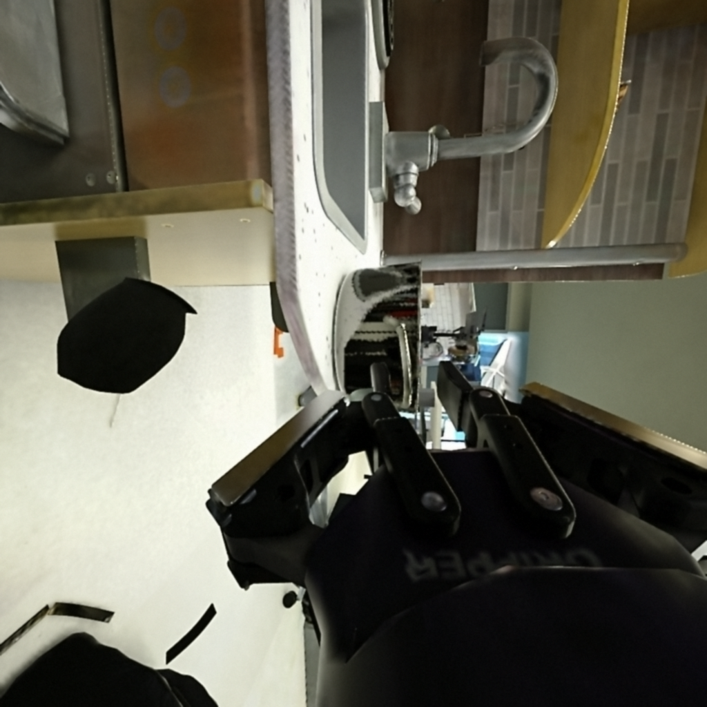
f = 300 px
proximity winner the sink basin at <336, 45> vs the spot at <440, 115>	the sink basin at <336, 45>
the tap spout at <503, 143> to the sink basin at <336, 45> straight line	0.204 m
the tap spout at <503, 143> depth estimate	0.331 m
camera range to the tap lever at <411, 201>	0.363 m
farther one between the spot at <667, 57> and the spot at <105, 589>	the spot at <105, 589>
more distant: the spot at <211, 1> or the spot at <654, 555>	the spot at <211, 1>
